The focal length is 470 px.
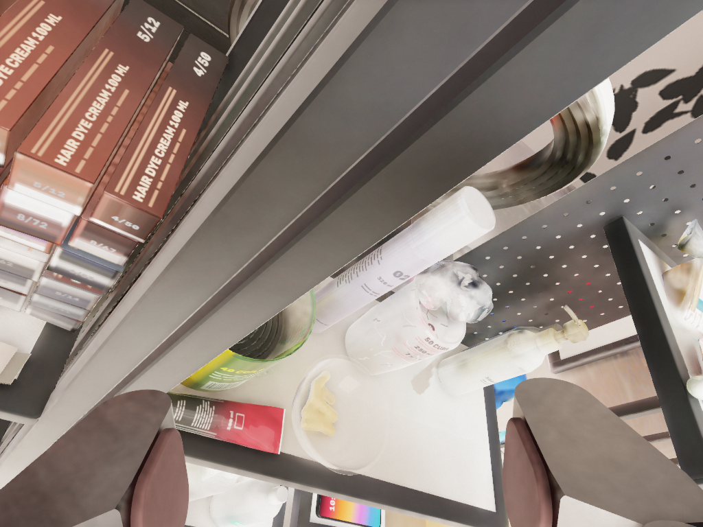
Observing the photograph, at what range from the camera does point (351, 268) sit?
21.11 inches

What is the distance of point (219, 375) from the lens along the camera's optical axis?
17.44 inches

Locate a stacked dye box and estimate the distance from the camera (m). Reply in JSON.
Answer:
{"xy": [69, 293], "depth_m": 0.358}

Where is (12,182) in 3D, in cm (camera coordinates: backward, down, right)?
(-27.4, -4.7, -19.6)

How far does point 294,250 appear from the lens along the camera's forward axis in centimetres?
18.2

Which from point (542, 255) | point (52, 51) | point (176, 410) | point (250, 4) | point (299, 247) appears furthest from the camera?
point (542, 255)

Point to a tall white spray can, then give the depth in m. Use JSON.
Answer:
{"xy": [432, 237], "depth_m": 0.449}

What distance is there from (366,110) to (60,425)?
0.396 meters

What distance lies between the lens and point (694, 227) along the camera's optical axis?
50.9 cm

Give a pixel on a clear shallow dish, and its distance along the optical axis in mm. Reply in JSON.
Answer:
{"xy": [359, 424], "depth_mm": 571}

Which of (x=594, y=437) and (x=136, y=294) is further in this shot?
(x=136, y=294)

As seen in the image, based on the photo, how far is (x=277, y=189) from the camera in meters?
0.155

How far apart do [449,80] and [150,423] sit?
123 millimetres

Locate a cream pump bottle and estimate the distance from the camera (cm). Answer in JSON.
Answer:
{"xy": [522, 344], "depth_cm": 62.3}

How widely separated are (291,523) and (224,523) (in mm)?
250

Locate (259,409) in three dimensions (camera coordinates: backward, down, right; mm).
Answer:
(-492, 152, -96)

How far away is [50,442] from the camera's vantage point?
0.437 metres

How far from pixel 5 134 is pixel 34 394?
0.232 m

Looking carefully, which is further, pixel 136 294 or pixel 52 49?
pixel 52 49

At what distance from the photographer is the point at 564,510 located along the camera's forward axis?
0.315ft

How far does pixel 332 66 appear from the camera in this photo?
0.121 m
